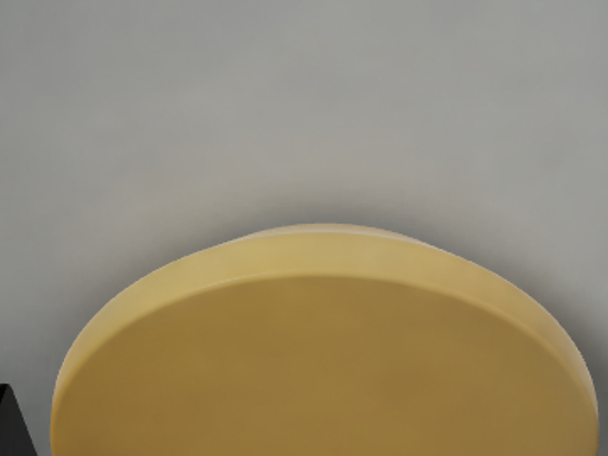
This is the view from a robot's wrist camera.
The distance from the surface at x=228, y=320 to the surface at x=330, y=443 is 25 mm.
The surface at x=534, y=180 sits 109 mm from the camera.
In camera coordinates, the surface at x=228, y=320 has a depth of 97 mm.
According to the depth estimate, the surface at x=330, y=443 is 111 mm from the camera.
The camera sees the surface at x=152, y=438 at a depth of 111 mm.
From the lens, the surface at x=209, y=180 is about 110 mm away.
